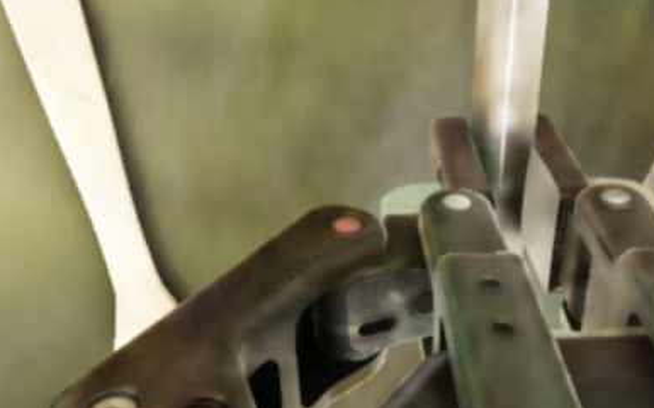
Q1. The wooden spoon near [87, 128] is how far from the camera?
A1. 0.235 metres

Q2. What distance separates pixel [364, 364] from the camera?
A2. 0.127 metres

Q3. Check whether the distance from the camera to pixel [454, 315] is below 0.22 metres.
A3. Yes

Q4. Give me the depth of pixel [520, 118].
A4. 0.149 metres

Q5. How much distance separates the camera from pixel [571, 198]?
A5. 0.134 metres

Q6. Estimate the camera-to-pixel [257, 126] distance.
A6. 0.259 metres

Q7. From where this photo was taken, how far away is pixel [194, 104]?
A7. 0.249 metres

